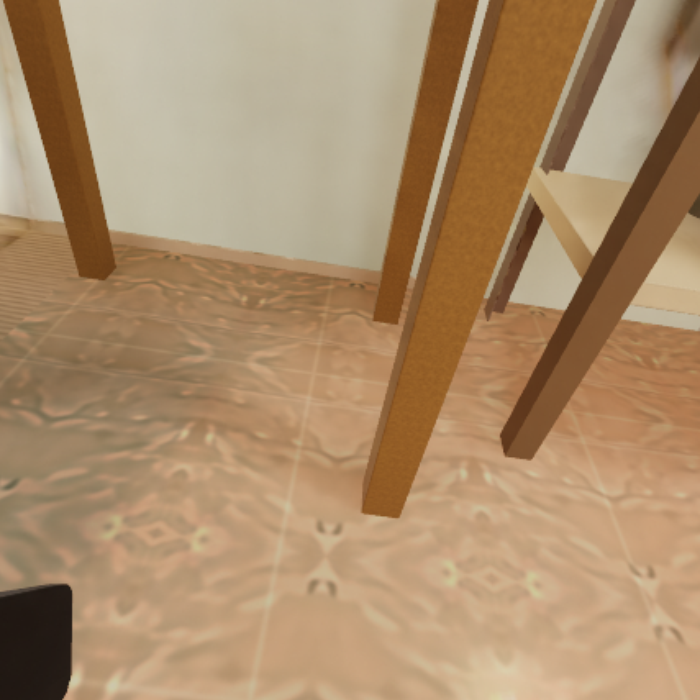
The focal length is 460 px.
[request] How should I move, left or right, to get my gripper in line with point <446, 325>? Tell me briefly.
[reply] Pretty sure it's right.
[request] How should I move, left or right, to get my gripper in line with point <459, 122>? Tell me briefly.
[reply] Pretty sure it's right.
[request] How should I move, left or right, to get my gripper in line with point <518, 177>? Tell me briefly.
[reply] Pretty sure it's right.
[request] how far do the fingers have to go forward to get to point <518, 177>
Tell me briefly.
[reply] I'd say 21.7 centimetres.
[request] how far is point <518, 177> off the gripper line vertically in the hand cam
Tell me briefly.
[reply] Around 13.9 centimetres up, I think.
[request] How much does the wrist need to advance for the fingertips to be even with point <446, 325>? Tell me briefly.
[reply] About 29.3 centimetres, forward only.
